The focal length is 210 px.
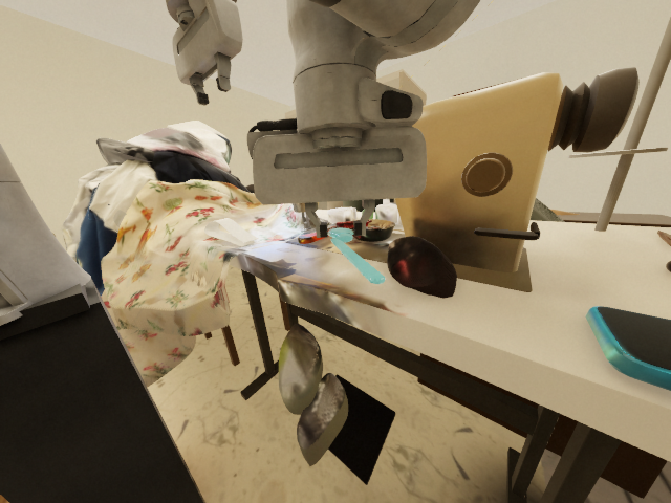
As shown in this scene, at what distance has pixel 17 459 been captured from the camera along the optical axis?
0.253 meters

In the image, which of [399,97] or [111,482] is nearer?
[399,97]

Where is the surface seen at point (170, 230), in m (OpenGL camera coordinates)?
(-0.450, 0.059, -0.573)

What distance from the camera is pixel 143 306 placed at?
1.559 feet

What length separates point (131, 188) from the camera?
63.4 cm

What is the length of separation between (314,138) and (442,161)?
0.182 meters

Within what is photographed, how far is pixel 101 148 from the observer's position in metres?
0.684

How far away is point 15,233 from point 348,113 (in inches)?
15.66

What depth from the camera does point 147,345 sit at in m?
0.535

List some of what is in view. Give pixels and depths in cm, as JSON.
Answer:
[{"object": "dark ribbed knob", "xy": [617, 96], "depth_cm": 19.8}, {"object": "sewing machine lever", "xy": [533, 234], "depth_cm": 23.1}, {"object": "phone", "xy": [611, 328], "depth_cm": 15.9}]

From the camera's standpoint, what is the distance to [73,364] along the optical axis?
0.277 meters

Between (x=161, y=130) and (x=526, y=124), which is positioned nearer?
(x=526, y=124)

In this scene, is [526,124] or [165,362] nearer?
[526,124]

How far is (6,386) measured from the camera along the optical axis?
240 millimetres

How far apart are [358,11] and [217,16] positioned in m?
0.335

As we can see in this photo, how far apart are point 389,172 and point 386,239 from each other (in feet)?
0.749

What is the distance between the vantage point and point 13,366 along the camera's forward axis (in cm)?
24.1

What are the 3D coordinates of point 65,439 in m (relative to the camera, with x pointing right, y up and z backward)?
(-0.362, -0.252, -0.282)
